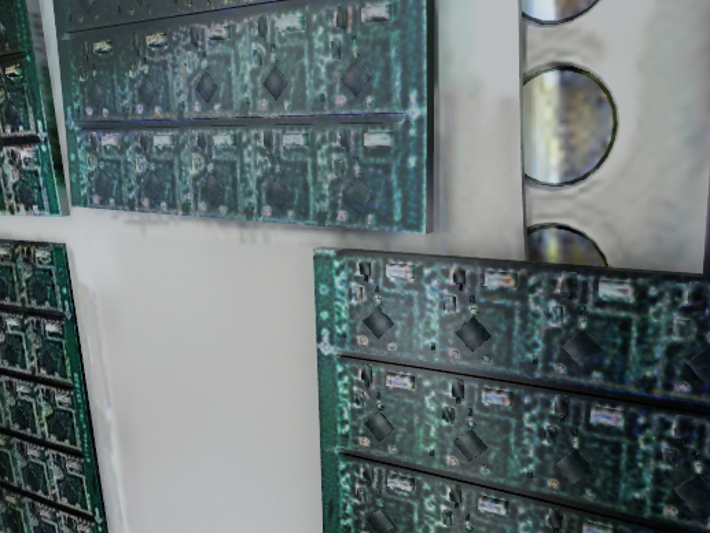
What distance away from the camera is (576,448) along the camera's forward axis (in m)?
0.120

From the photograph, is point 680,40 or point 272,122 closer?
point 680,40

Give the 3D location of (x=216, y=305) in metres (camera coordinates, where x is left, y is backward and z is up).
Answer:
(0.036, -0.168, -0.010)

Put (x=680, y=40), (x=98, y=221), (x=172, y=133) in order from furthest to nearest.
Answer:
(x=98, y=221) → (x=172, y=133) → (x=680, y=40)

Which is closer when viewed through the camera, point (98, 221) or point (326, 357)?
point (326, 357)

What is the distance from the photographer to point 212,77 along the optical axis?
0.493 feet

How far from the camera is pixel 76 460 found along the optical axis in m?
0.215

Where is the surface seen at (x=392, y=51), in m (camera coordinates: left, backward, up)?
(-0.007, -0.124, 0.041)

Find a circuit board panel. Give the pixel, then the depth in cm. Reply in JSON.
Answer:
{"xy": [24, 478], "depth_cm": 23.5}

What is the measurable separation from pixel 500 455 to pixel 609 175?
0.190ft

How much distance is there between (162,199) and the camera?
166mm

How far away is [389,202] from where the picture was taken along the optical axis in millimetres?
130

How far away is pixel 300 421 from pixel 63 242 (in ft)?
0.316

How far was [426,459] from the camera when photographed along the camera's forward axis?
0.136 metres

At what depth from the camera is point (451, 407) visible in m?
0.131

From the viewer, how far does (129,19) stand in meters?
0.162

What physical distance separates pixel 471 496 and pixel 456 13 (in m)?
0.095

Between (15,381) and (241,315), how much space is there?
11.0 cm
